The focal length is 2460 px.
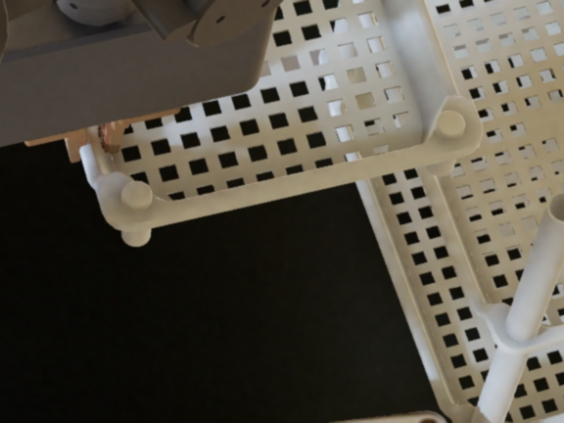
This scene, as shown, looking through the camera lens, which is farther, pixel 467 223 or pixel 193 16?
pixel 467 223

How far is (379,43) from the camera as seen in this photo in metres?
1.36

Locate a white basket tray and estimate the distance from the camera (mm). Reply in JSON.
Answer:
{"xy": [449, 117], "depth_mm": 1089}

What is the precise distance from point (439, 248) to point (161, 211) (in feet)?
1.60

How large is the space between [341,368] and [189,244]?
0.12m

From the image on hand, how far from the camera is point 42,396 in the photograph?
1.47 metres

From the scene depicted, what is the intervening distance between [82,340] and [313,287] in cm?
14.5

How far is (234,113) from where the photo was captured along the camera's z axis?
1.13 m

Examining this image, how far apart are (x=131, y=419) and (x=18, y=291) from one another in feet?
0.36

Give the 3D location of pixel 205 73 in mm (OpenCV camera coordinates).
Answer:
(-32, -57, 1018)

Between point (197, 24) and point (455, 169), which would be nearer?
point (197, 24)

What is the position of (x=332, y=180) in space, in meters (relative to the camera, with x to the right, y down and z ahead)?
(0.022, -0.014, 1.078)

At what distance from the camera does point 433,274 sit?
1473 millimetres

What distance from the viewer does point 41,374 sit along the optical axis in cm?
147.4

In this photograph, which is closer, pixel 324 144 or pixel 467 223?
pixel 467 223

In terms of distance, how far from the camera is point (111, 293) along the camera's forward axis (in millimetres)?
1501

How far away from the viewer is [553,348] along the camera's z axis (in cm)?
145.6

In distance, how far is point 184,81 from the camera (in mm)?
1020
